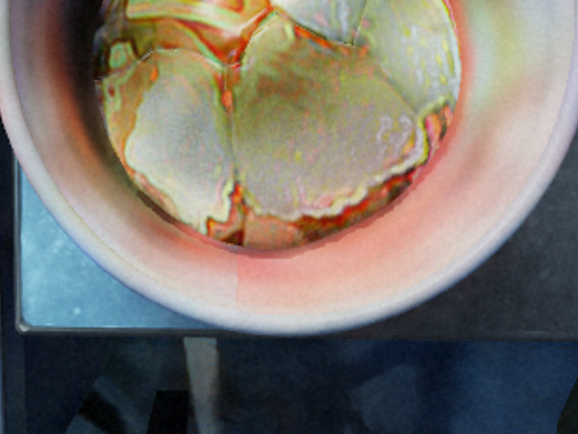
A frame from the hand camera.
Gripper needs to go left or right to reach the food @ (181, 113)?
left
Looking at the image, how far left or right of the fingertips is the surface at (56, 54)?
left: 5.1 centimetres
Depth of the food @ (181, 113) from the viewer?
23.3 centimetres
